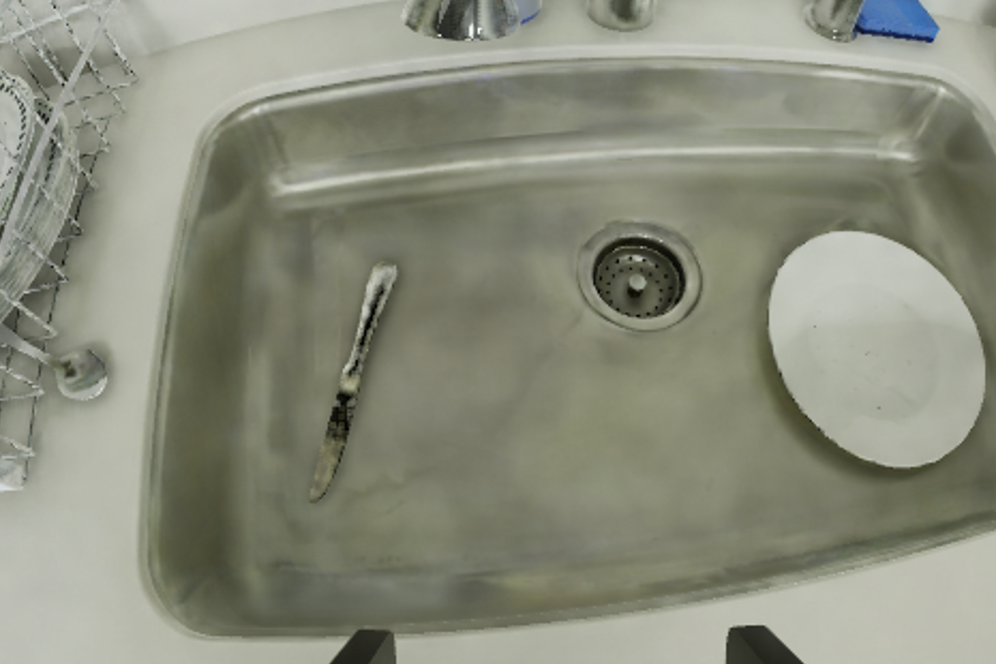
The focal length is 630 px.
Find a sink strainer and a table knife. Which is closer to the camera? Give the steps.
Sink strainer: pixel (611, 285), depth ~ 58.8 cm
Table knife: pixel (363, 339), depth ~ 51.5 cm
Compare the depths: 51.5 < 58.8
Answer: table knife
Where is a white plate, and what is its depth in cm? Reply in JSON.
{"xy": [892, 397], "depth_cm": 50.0}
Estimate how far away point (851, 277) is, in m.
0.542
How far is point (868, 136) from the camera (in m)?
0.577
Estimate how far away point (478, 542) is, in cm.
45.9
